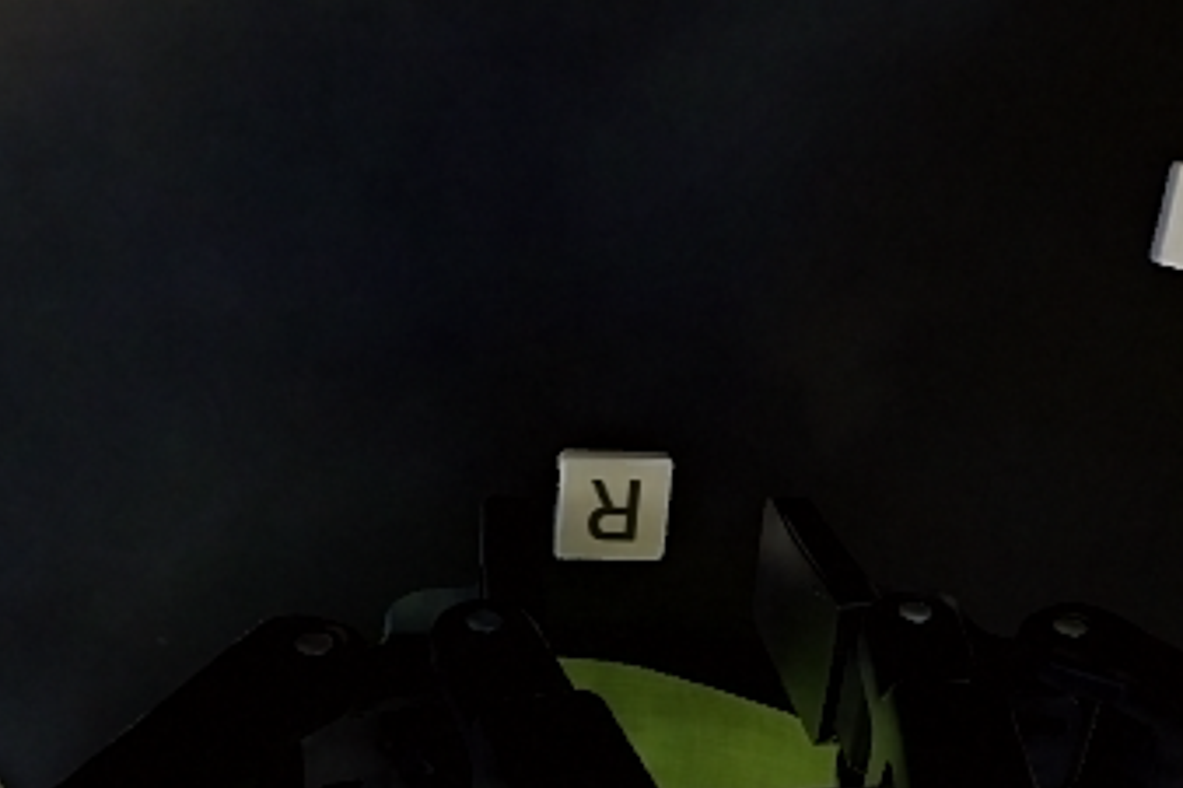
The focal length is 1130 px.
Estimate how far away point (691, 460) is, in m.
0.187
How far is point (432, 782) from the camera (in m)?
0.115
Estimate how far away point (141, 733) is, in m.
0.094
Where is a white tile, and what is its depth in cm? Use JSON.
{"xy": [596, 520], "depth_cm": 18.3}
